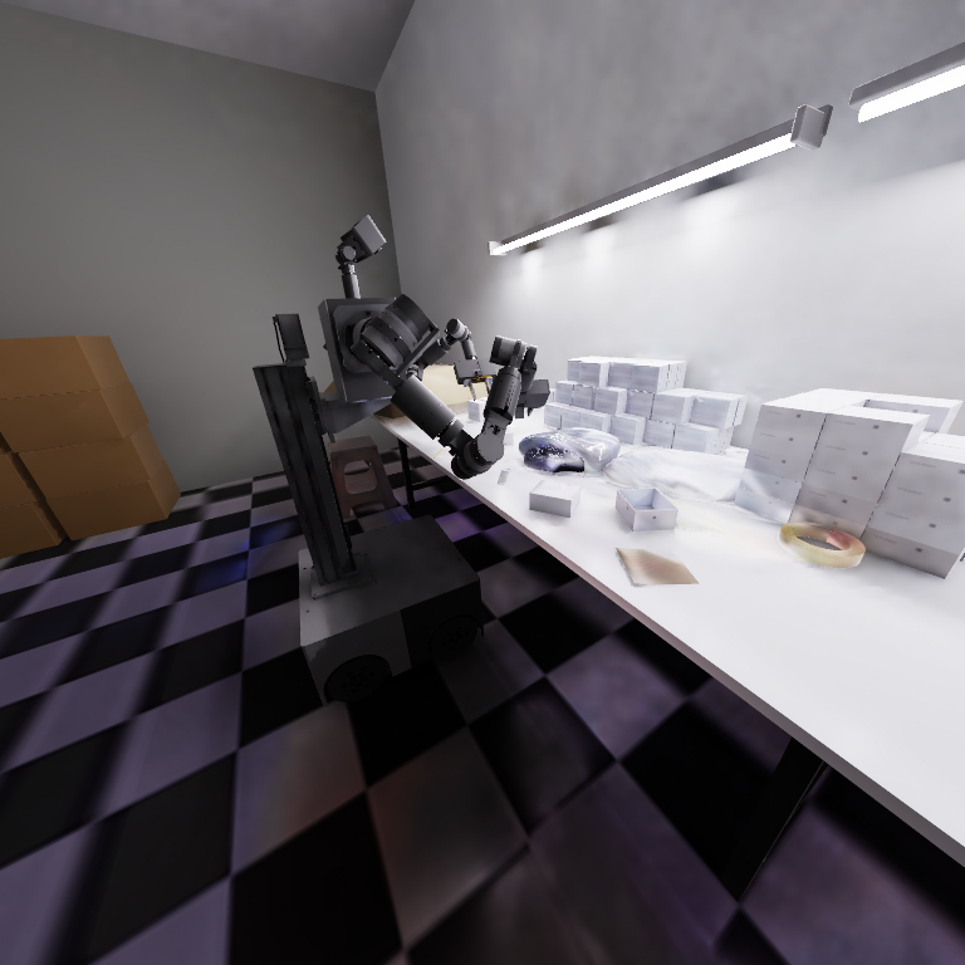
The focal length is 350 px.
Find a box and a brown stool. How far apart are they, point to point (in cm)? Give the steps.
Box: pixel (878, 435), depth ~ 54.3 cm
Brown stool: pixel (354, 446), depth ~ 228.2 cm
Offset in the image plane ~ 146.6 cm
Depth offset = 228.2 - 54.3 = 173.9 cm
Straight-line distance = sqrt(offset in the image plane**2 + depth offset**2) = sqrt(146.6**2 + 173.9**2) = 227.4 cm
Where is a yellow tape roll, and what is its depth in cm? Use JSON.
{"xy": [839, 558], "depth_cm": 55.0}
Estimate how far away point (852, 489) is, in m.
0.585
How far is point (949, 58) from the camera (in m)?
0.569
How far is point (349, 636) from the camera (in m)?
1.048
